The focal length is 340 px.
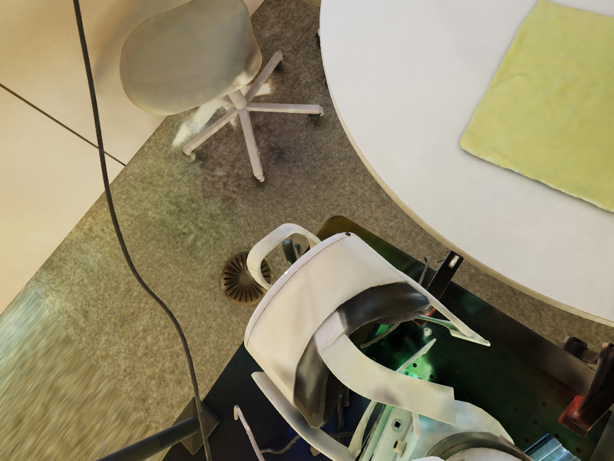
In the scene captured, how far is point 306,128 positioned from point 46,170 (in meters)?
1.08

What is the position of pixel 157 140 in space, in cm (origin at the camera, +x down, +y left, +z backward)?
(-44.4, 73.6, -168.4)

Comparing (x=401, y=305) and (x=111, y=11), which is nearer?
(x=401, y=305)

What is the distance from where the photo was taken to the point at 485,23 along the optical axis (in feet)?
2.25

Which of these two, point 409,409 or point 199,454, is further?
point 199,454

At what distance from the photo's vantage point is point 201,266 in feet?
4.76

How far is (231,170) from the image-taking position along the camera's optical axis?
5.095ft

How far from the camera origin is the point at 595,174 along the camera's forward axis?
56.4 centimetres

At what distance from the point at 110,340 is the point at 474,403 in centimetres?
146.0

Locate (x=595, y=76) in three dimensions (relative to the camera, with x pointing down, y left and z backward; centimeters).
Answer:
(-27.3, -51.2, -60.7)

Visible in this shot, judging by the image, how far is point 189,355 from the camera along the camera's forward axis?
367 millimetres

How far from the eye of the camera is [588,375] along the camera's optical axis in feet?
1.50

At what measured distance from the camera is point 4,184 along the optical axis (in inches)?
50.95

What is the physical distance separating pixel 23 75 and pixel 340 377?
1465 mm

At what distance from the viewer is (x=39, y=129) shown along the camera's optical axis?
1.28m

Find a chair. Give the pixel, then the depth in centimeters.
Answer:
(167, 65), 115.5 centimeters

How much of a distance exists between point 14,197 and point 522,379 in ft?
5.66

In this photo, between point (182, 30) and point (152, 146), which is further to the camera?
point (152, 146)
